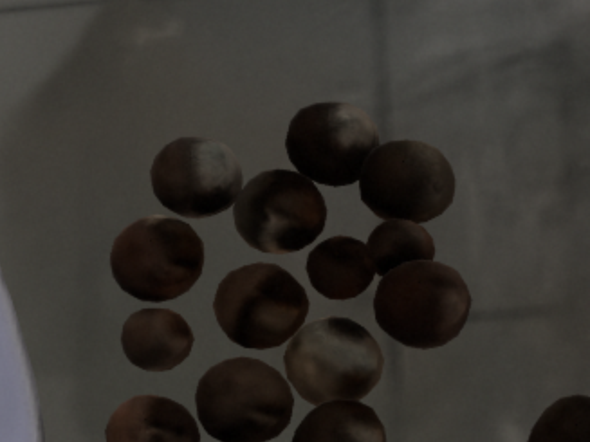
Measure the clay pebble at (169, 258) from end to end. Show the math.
Actual size ≈ 2.3 cm
Edges: (110, 258), (203, 258)
Size in the image = 203 - 110 = 93 px
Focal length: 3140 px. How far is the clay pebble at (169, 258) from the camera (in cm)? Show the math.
Distance from the camera = focal length · actual size / size in the image = 3140 · 2.3 / 93 = 77.7 cm
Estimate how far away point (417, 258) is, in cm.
76.3
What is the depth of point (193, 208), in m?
0.78
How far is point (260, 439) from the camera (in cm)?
74.9
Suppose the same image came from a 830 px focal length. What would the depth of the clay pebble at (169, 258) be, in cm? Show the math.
Distance from the camera = focal length · actual size / size in the image = 830 · 2.3 / 93 = 20.5 cm
